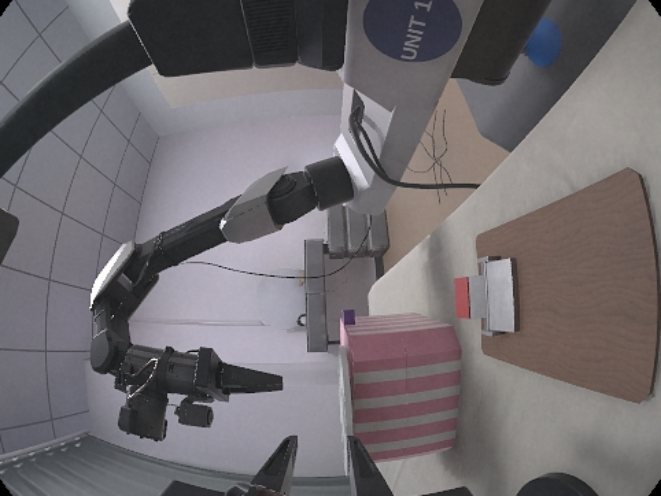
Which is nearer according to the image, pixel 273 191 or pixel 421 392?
pixel 421 392

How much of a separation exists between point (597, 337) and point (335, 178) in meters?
0.40

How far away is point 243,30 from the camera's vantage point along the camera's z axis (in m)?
0.17

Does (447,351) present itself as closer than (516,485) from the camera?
No

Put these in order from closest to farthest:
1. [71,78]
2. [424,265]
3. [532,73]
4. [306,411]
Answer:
[71,78], [532,73], [424,265], [306,411]

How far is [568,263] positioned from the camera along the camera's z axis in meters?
0.14

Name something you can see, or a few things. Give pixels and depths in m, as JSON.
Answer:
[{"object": "clipboard", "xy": [595, 250], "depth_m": 0.111}]

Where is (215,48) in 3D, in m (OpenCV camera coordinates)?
(-0.097, -0.168, 0.178)

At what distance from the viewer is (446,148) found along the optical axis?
1.13m

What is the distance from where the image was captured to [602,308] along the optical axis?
0.10 metres

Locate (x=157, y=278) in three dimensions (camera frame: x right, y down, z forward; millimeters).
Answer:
(-325, 58, 450)

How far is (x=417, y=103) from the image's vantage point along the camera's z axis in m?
0.23

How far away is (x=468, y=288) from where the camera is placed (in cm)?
23.8

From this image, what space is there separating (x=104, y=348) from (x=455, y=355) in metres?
0.47

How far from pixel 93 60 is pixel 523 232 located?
0.38 metres

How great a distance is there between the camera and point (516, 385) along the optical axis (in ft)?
0.62

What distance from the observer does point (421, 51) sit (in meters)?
0.17

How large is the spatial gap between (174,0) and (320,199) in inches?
13.90
